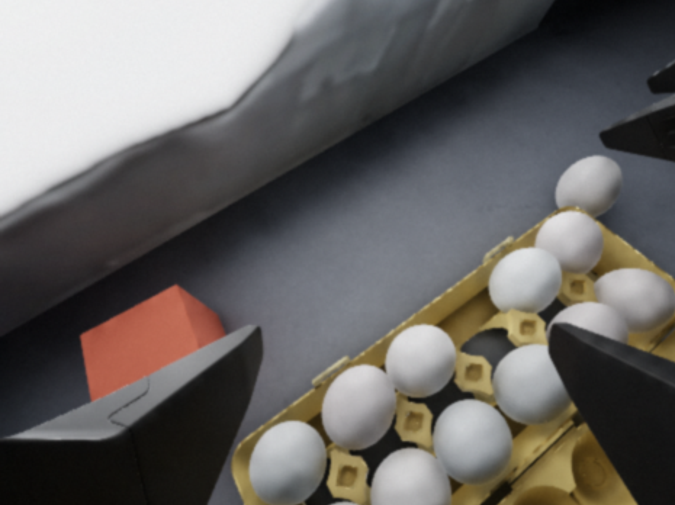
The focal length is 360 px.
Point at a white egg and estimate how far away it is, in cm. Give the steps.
Location: (407, 366)
Endpoints: (420, 325), (420, 397)
Span in pixels = 397 - 325 = 72 px
Physical span ~ 4.0 cm
Depth = focal length * physical span / span in pixels = 360 * 4.0 / 72 = 20.0 cm
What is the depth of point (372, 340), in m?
0.250
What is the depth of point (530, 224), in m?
0.287
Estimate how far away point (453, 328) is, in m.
0.247
